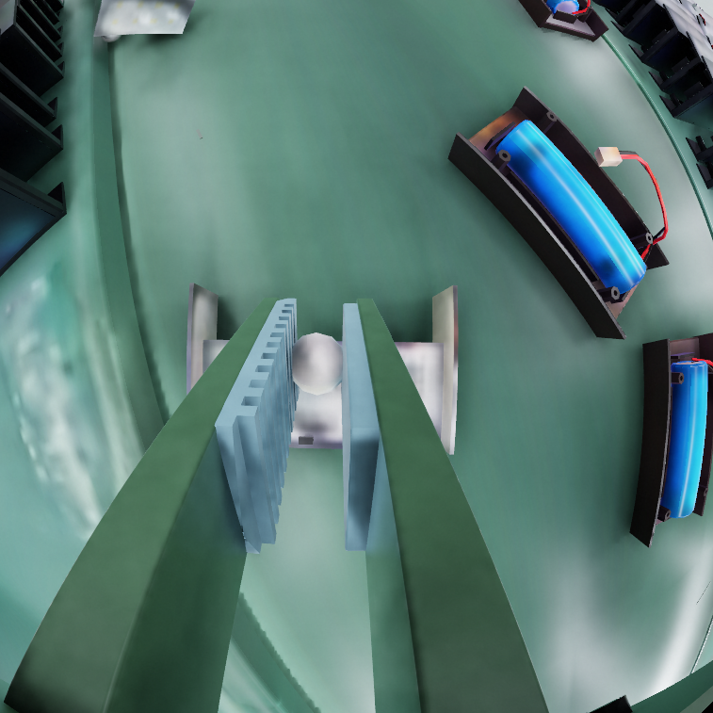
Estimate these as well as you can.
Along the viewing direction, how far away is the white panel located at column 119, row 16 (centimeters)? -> 7.2
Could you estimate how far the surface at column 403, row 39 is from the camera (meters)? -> 0.109
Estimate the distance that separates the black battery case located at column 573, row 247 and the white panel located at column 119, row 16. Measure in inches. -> 7.8
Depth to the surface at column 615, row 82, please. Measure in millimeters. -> 117
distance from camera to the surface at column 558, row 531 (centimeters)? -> 11.4
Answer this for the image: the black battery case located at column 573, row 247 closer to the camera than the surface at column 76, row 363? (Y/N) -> N
